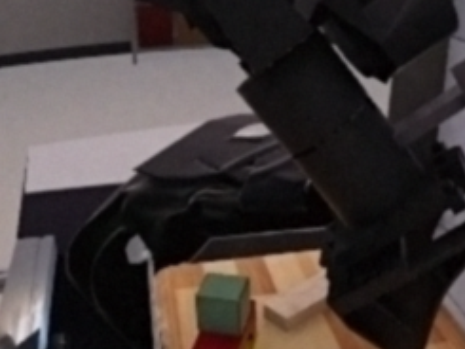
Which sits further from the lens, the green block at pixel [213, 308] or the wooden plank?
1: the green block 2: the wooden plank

2: the wooden plank

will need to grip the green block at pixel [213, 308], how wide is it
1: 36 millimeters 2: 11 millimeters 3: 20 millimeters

1: 36 millimeters

